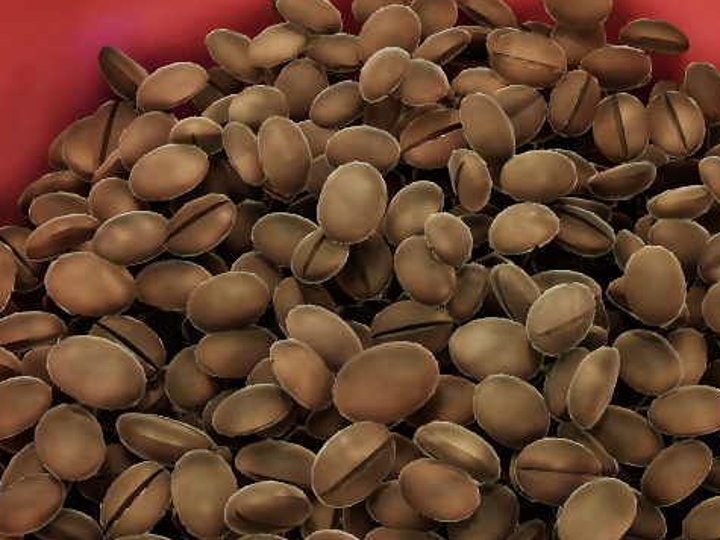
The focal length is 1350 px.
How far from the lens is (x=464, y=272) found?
15.5 cm

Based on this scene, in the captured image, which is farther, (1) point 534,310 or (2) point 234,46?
(2) point 234,46

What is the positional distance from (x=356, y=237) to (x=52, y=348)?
38 millimetres

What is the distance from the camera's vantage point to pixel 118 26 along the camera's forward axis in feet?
0.57

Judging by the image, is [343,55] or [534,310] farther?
[343,55]

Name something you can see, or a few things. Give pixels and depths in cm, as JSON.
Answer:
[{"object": "coffee bean", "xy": [544, 470], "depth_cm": 14.4}]

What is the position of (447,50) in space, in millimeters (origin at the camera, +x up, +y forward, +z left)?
(27, 168, -11)

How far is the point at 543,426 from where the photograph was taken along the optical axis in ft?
0.49

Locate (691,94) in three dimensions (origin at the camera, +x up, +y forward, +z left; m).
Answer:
(0.022, 0.167, -0.042)

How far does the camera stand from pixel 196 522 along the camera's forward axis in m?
0.14

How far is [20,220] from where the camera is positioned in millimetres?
177

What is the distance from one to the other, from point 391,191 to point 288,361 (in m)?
0.03

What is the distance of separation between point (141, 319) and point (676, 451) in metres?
0.07

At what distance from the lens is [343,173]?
0.15 m

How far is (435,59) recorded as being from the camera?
168mm

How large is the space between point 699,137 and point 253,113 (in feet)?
0.18

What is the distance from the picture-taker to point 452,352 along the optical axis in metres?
0.15
